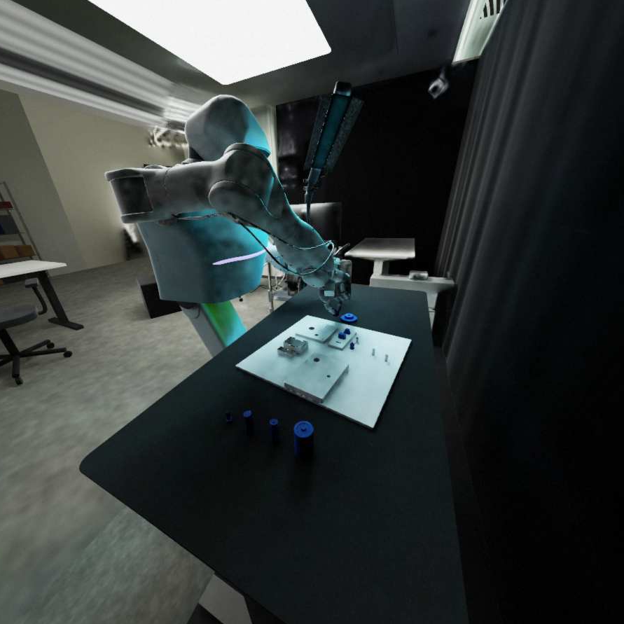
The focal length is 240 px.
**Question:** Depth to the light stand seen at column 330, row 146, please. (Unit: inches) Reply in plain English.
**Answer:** The range from the camera to the light stand seen at column 330, row 146 is 33.9 in.

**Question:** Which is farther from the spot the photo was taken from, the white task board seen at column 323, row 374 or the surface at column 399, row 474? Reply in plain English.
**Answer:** Checking the white task board seen at column 323, row 374 against the surface at column 399, row 474, the farther from the camera turns out to be the white task board seen at column 323, row 374.

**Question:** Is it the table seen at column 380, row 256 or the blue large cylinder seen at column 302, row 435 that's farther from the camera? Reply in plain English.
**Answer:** Comparing the table seen at column 380, row 256 with the blue large cylinder seen at column 302, row 435, the object at greater depth is the table.

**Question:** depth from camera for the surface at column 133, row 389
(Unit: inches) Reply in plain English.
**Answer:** The range from the camera to the surface at column 133, row 389 is 63.4 in.

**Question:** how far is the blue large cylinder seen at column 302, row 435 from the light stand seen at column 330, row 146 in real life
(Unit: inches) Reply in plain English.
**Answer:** Measured point to point, the light stand seen at column 330, row 146 and the blue large cylinder seen at column 302, row 435 are 36.8 in apart.

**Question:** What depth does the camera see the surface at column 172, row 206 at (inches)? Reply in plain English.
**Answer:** The surface at column 172, row 206 sits 19.1 in from the camera.

